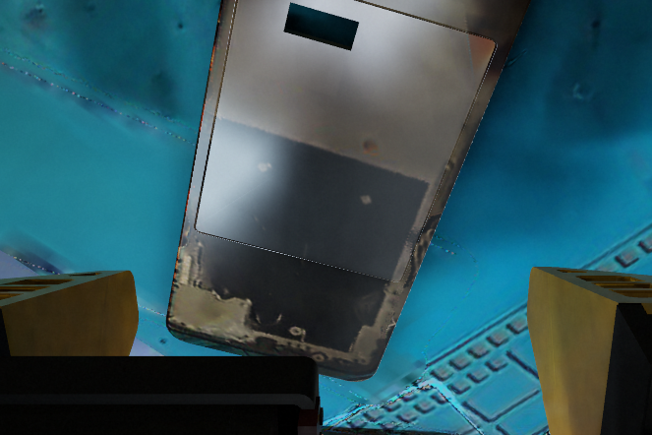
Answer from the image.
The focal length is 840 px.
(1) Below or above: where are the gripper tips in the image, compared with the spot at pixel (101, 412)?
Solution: above
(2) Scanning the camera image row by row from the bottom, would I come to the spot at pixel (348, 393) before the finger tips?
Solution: yes
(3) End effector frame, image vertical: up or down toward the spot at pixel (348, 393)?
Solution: down
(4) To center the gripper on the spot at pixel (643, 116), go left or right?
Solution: right
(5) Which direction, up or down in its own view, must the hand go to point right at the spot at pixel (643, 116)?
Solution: up
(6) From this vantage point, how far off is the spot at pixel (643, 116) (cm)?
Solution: 21.9 centimeters
